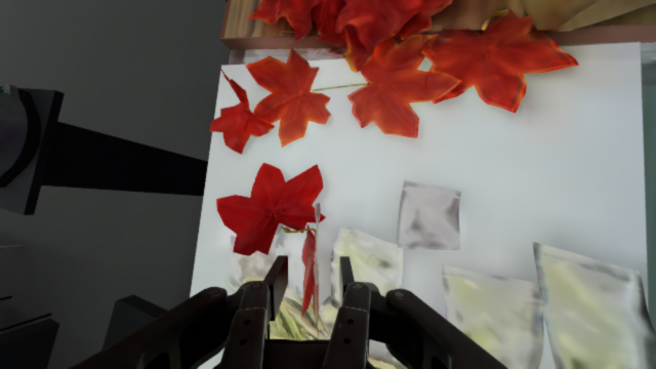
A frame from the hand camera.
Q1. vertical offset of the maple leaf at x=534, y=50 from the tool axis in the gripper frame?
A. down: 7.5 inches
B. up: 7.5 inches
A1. B

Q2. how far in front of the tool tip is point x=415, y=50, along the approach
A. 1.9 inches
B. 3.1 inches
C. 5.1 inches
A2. C

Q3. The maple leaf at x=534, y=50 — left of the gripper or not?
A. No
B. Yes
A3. A

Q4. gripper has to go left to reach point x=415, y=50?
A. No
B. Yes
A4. A

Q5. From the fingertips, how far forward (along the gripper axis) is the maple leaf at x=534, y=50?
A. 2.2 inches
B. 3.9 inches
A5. B

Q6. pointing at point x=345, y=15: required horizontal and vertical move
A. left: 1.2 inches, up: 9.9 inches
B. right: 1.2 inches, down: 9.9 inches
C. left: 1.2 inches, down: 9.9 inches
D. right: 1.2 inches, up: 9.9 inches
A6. D

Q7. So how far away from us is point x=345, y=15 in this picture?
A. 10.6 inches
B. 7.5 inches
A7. A

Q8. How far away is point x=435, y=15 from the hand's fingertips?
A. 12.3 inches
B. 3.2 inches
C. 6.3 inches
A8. A

